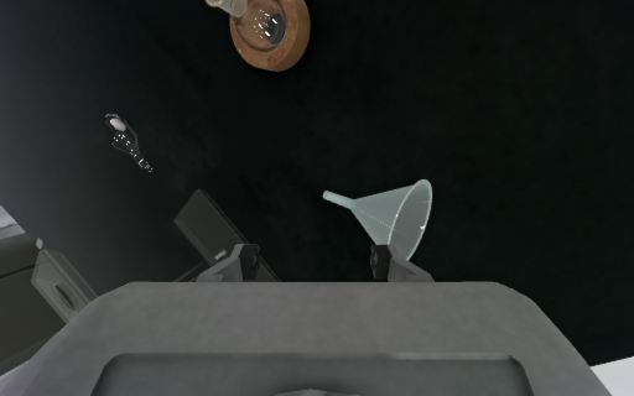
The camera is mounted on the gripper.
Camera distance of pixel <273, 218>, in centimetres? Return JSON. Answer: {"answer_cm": 35.9}
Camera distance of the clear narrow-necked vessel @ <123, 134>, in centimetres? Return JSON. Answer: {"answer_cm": 38.6}
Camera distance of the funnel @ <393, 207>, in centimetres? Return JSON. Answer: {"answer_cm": 21.8}
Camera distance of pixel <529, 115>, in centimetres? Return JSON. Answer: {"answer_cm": 21.6}
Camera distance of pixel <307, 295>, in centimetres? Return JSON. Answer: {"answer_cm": 11.6}
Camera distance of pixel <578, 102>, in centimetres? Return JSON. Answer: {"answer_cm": 20.1}
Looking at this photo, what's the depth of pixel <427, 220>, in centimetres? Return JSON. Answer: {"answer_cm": 27.7}
